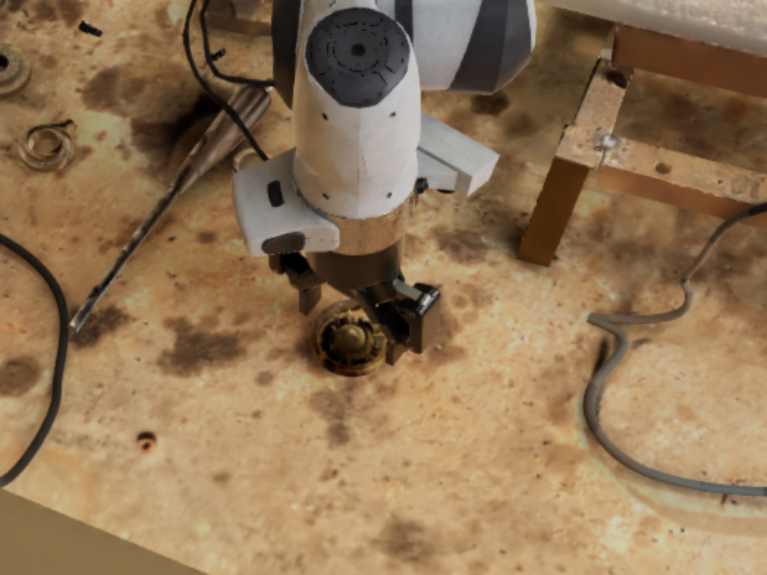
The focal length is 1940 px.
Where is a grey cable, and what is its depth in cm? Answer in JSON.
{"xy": [701, 486], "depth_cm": 145.1}
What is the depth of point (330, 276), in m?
1.422
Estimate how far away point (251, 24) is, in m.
1.705
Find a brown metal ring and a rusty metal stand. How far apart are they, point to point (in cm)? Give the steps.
Brown metal ring: at (53, 162), depth ≈ 164.9 cm
Rusty metal stand: at (631, 46), depth ≈ 146.0 cm
Difference across the image ≈ 46.6 cm
Depth difference = 164.9 - 146.0 = 18.9 cm
Total distance = √(difference across the image² + depth difference²) = √(46.6² + 18.9²) = 50.3 cm
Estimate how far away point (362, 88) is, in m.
1.246
